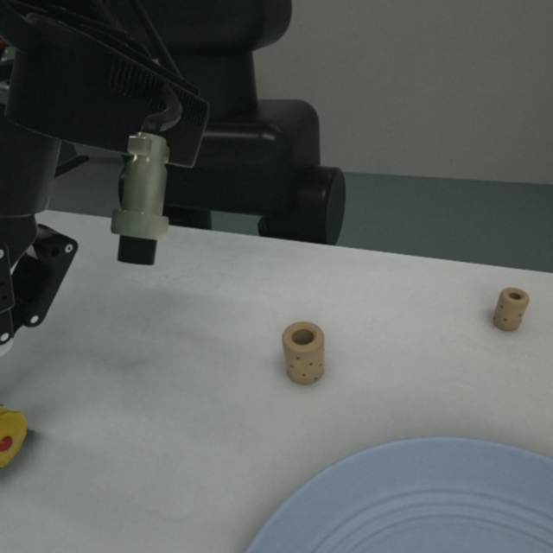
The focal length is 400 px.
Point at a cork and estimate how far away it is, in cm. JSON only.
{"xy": [304, 342], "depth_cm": 25.0}
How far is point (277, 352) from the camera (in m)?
0.27
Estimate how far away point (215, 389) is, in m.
0.25
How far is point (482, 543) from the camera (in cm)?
16.9
